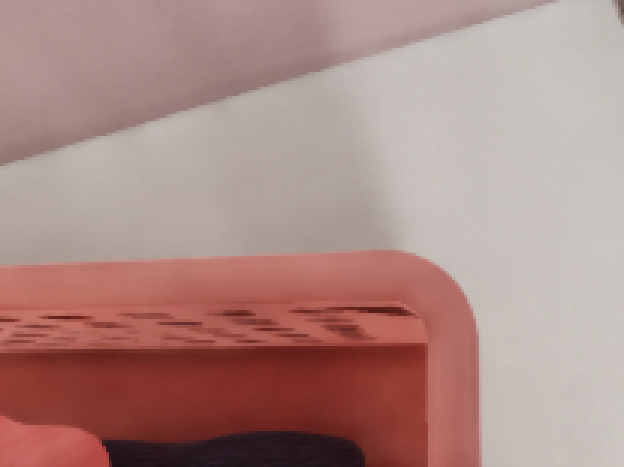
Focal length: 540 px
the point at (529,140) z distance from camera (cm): 23.3
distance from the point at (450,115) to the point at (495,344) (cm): 10.6
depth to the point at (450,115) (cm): 24.5
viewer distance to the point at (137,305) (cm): 11.1
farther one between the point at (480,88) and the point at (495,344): point at (480,88)
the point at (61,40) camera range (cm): 23.6
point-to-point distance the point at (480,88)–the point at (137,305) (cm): 19.1
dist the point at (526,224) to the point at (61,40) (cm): 19.0
